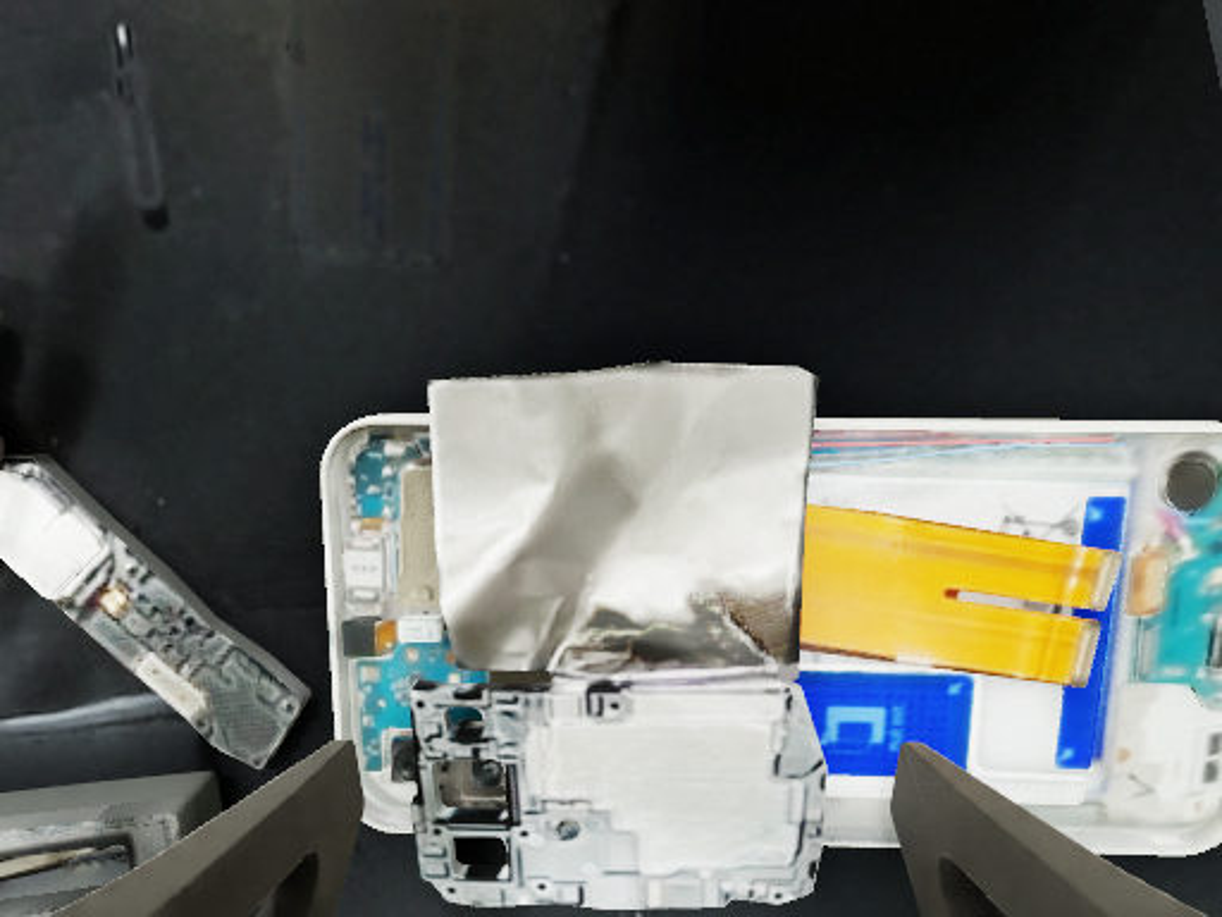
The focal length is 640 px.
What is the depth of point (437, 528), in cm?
10.0
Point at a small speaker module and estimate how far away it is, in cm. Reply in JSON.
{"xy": [151, 593], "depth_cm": 11.8}
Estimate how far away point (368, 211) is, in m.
0.112
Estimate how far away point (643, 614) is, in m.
0.104
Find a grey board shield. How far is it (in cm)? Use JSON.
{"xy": [686, 727], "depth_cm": 10.8}
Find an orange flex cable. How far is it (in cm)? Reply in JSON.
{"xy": [869, 593], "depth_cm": 10.8}
